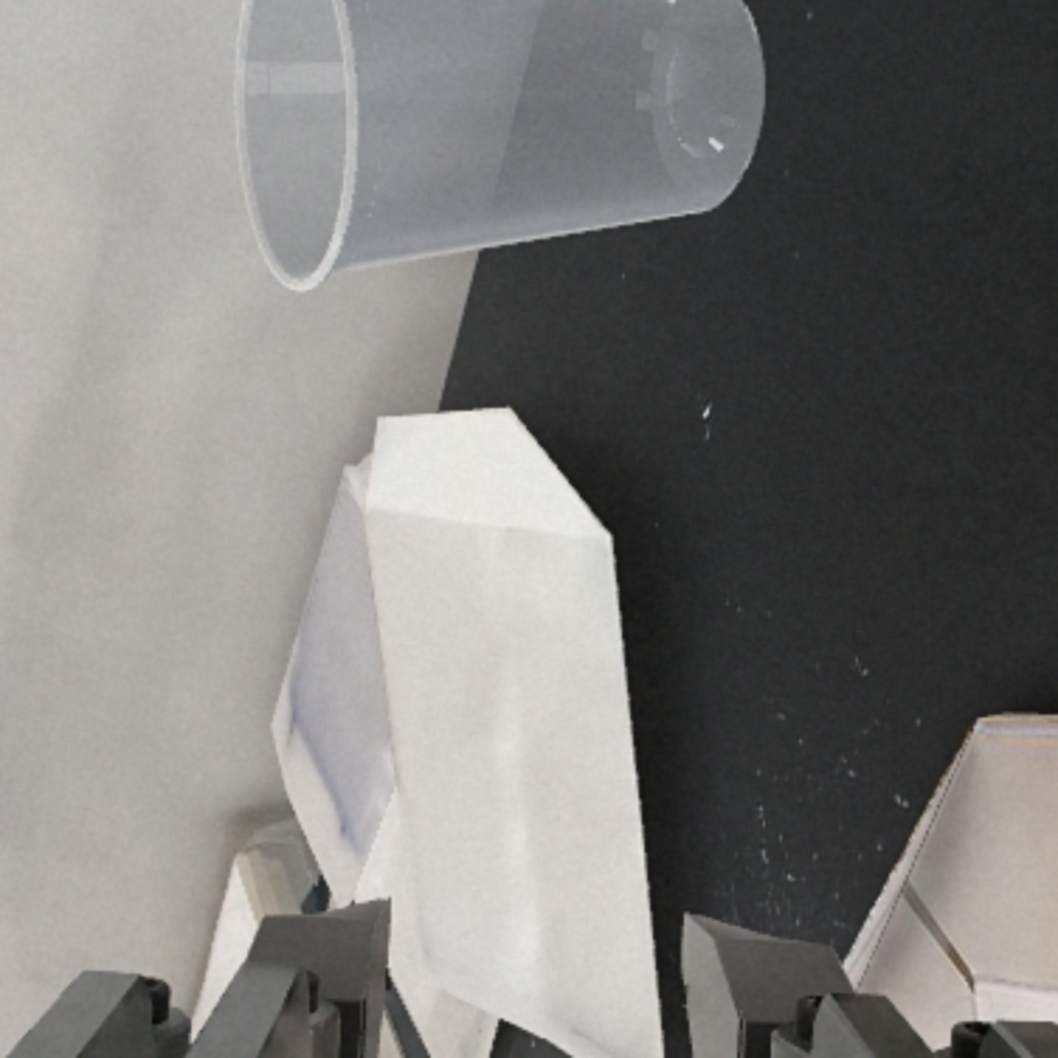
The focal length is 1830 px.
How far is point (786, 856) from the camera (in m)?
0.461
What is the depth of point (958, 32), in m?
0.376
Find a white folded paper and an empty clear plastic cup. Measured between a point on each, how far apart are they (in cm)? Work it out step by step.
White folded paper: at (536, 603), depth: about 53.7 cm
Empty clear plastic cup: at (606, 80), depth: about 41.8 cm
Offset across the image: about 13.2 cm
Depth offset = 53.7 - 41.8 = 11.9 cm
Distance = sqrt(offset across the image^2 + depth offset^2) = sqrt(13.2^2 + 11.9^2) = 17.8 cm
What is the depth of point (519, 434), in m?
0.535
